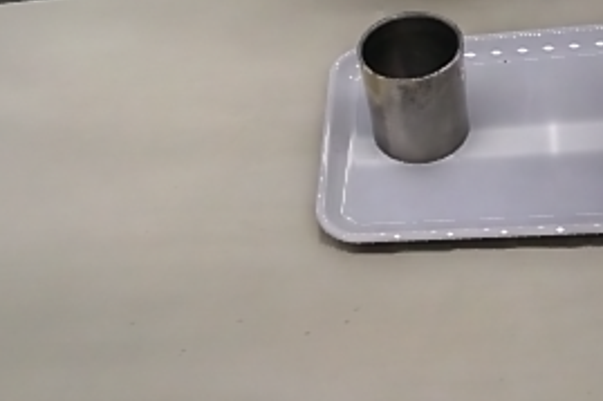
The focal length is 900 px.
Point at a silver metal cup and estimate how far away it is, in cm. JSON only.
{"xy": [424, 59], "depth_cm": 64.6}
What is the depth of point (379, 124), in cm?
62.0
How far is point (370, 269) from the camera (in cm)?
58.0
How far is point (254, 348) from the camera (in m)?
0.558
